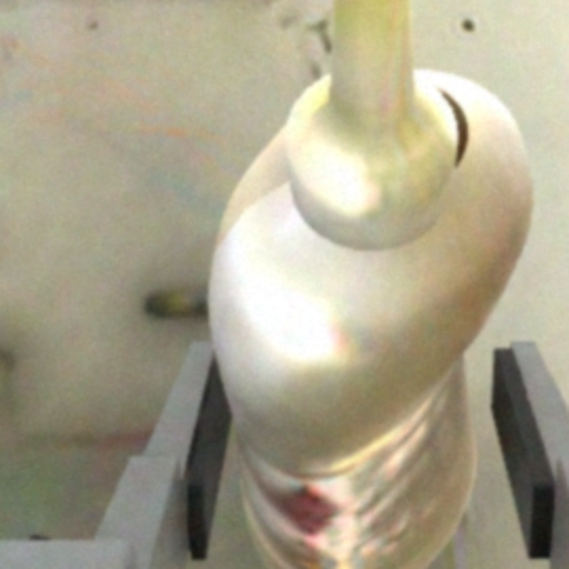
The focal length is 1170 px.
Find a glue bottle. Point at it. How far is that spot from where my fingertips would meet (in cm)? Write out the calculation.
Where the fingertips would meet: pixel (363, 378), depth ≈ 20.4 cm
Glue bottle: pixel (388, 500), depth ≈ 19.3 cm
Ahead = object depth − fingertip depth = 19.3 − 20.4 = -1.1 cm
Right of the fingertips ≈ 0.4 cm
Down from the fingertips ≈ 1.9 cm
Distance = √(ahead² + right² + down²) = √((-1.1)² + 0.4² + 1.9²) = 2.2 cm
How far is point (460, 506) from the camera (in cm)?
22.8
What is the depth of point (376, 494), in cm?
18.8
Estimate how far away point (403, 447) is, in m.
0.185
